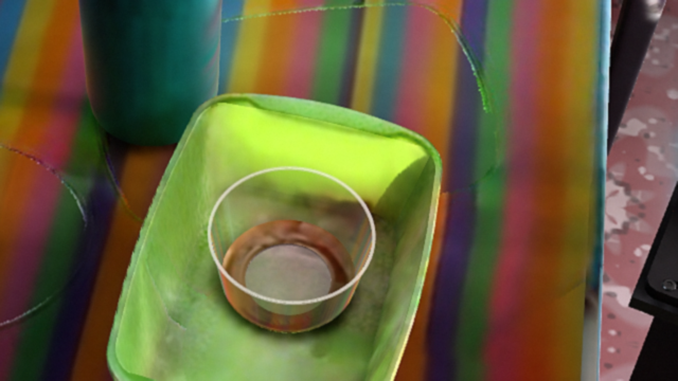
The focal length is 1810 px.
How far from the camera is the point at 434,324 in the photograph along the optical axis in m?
1.211

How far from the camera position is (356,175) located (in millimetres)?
1236

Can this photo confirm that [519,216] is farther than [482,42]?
No

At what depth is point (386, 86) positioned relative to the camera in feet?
4.370

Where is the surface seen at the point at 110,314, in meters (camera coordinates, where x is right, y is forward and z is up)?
(-0.151, 1.198, -0.082)

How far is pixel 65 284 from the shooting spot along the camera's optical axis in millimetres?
1210

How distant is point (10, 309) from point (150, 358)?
106mm

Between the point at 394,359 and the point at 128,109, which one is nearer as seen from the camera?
the point at 394,359

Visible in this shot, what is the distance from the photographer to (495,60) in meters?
1.354

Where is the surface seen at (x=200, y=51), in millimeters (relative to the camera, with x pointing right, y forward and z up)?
(-93, 1216, 94)

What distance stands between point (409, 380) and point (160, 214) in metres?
0.196

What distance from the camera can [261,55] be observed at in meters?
1.342

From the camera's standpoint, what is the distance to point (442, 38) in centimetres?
136.4

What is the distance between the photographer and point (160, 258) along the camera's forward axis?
3.842ft

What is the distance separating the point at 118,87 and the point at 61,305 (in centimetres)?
15.3

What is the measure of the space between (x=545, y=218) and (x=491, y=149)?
0.069 metres

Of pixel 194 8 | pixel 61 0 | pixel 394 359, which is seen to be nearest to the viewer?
pixel 394 359
